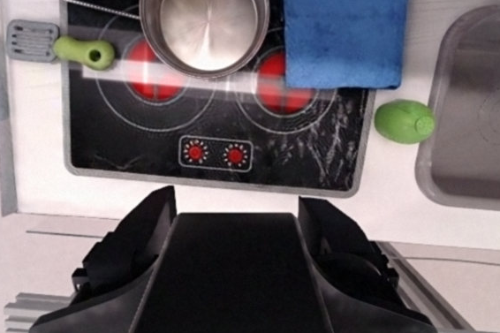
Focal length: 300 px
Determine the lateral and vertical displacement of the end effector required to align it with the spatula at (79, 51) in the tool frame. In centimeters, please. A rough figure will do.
left: 13 / up: 7

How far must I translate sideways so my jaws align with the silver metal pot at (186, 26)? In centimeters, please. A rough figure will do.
left: 5

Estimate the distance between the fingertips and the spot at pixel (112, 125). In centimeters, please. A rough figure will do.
18

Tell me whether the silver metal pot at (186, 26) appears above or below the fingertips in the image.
above

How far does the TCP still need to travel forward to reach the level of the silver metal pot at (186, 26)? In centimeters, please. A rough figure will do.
15

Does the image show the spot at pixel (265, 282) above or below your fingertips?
below

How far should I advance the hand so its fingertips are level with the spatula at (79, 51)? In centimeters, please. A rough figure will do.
14

